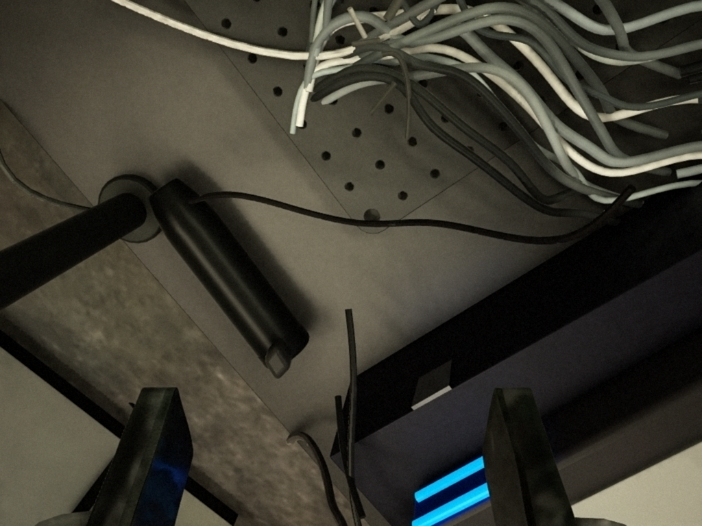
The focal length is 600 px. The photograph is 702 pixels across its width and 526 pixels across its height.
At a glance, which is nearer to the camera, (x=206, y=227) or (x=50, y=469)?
(x=206, y=227)

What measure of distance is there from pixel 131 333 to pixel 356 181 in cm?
121.6

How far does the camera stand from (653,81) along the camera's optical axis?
14.30 inches

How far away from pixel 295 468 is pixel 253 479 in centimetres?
12.6

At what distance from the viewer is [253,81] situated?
0.384 metres

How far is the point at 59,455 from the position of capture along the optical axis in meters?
1.336

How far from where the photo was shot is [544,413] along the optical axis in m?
0.355

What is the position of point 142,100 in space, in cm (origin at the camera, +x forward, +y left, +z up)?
(41.7, 14.4, 11.2)

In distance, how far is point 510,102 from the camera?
1.198 feet

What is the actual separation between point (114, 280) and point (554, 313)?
4.133 ft

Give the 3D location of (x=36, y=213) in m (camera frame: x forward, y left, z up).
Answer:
(1.374, 0.715, 0.113)

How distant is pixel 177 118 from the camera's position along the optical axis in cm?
41.7

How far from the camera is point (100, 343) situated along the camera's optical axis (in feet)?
4.891

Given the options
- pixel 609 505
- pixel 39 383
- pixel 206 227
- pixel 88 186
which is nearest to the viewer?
pixel 609 505

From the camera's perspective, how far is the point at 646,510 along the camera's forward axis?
12.42 inches

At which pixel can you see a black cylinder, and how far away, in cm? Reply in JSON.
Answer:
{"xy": [251, 290], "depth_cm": 42.1}

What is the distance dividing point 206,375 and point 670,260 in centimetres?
131.2

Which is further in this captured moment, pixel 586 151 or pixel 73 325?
pixel 73 325
